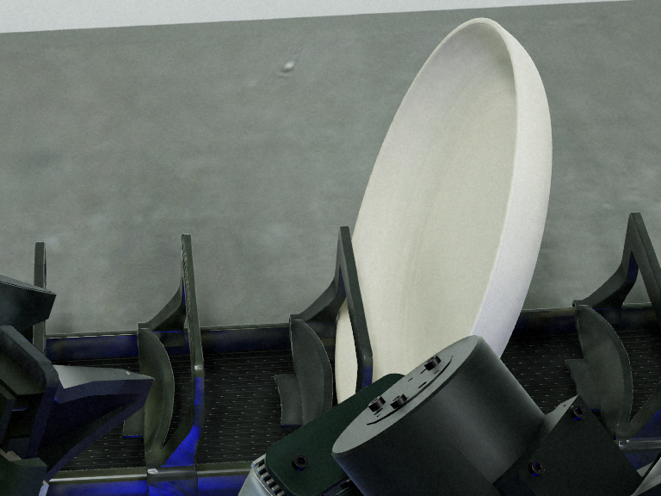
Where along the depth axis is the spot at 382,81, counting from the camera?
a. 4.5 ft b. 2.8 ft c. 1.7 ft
a.
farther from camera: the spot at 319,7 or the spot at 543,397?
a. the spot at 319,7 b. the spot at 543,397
a.
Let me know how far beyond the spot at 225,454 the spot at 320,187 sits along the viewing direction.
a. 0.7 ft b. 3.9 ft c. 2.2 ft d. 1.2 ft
a.
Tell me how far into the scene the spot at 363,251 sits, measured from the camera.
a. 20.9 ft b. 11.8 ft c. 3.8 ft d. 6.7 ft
c.
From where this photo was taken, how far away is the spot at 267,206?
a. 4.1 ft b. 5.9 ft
a.
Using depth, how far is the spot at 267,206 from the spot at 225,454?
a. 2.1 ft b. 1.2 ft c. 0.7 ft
c.
